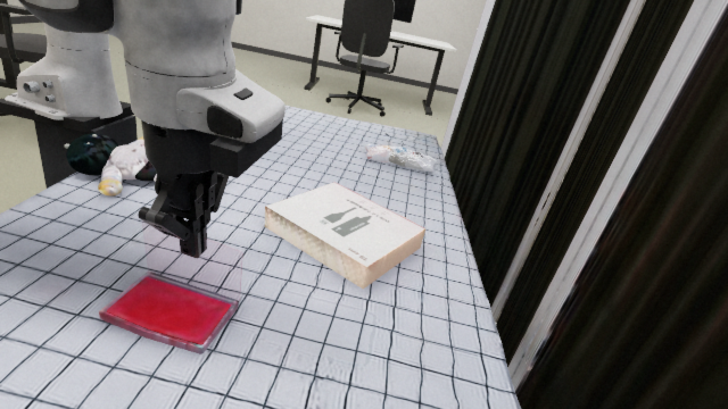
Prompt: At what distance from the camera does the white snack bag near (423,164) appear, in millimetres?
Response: 1015 millimetres

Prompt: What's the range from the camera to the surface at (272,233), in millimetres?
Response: 661 millimetres

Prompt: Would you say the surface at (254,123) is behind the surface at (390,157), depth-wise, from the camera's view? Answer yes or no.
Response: no

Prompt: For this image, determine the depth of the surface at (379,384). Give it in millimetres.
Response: 442 millimetres

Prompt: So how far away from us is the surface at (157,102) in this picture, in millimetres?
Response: 331 millimetres

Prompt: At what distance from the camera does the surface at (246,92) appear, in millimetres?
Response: 357 millimetres

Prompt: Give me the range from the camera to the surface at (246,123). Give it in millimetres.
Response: 333 millimetres

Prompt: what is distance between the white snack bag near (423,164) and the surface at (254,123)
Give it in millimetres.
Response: 722 millimetres

